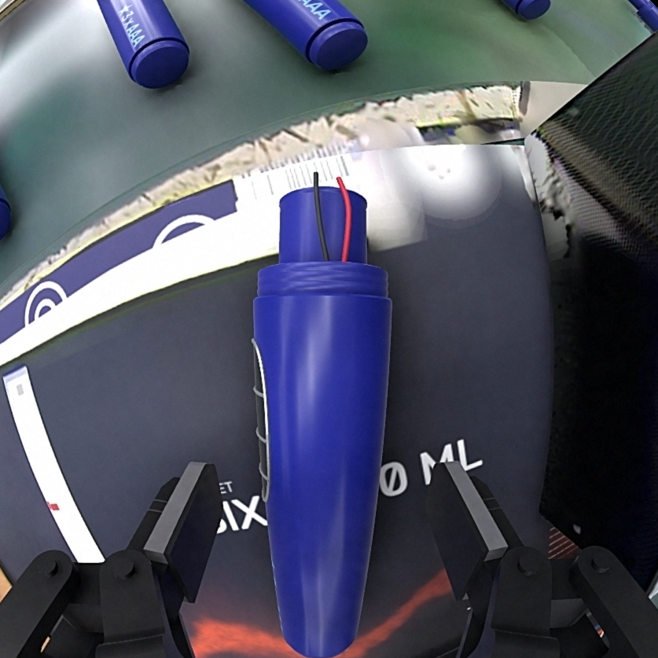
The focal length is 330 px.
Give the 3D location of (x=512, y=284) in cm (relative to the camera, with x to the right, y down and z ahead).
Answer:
(7.5, -1.9, 12.1)

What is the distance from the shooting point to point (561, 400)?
0.367 feet

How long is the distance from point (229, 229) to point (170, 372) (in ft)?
0.19

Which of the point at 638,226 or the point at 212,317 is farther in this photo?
the point at 212,317

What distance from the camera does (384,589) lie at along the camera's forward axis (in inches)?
4.63

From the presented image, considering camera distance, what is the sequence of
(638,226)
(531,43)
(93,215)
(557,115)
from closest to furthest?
(638,226), (557,115), (93,215), (531,43)

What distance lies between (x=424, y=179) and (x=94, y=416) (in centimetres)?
16.7

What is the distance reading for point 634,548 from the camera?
0.189 ft

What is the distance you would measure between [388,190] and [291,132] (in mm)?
47

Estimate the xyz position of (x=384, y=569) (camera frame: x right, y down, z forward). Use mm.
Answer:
(25, 105, 118)

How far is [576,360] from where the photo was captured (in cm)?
10.3

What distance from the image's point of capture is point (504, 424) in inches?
4.73

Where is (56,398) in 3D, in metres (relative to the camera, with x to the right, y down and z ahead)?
(-0.123, 0.029, 0.112)

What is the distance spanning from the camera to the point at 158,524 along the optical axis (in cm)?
6.0

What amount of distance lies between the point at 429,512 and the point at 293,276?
0.08 metres

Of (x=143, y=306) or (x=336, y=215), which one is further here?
(x=143, y=306)

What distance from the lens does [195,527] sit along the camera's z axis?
0.07 metres

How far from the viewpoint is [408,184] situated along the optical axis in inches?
4.68

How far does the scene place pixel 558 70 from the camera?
138 millimetres

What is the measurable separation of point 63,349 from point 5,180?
13.8 centimetres

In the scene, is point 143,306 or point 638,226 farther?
point 143,306

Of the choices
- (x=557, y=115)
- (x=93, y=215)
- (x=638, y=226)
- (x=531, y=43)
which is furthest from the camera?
(x=531, y=43)

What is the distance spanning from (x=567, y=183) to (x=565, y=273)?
0.04 m
